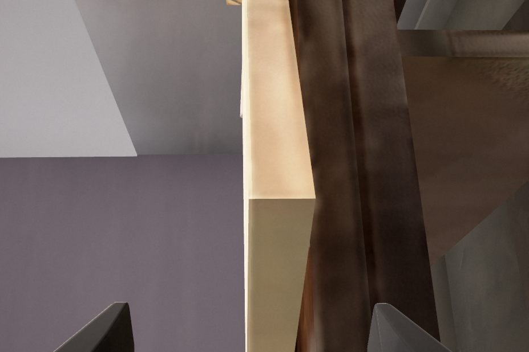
Prompt: to get to the small wooden board at (265, 36), which way does the gripper go and how far on each axis
Response: 0.6 centimetres to the right; 2.8 centimetres up; 12.3 centimetres forward.

Prompt: From the fingertips, how would one move along the gripper's axes to arrive at the surface at (259, 167)?
Response: 0.3 centimetres to the right; 0.9 centimetres up; 5.4 centimetres forward.

Prompt: How far away along the pointing direction is the surface at (382, 264) from the gripper fingertips?
Response: Approx. 8.2 centimetres.

